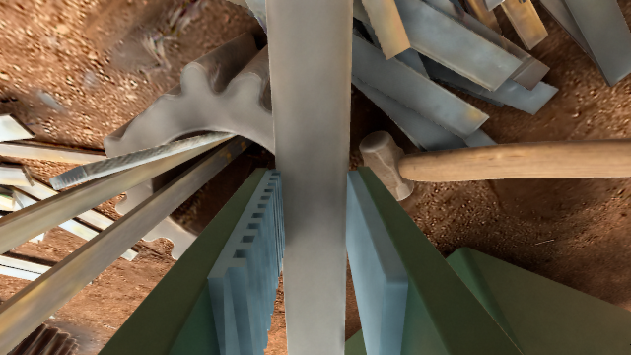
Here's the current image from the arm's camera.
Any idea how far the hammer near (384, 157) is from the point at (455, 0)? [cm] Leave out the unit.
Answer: 15.7
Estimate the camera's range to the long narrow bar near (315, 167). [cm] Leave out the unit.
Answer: 7.6
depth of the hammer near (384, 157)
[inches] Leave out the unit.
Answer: 12.2
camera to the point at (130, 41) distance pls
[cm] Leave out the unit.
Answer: 28.9
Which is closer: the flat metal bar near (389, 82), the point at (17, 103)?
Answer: flat metal bar near (389, 82)
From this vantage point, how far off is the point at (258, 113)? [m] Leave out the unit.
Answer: 0.178
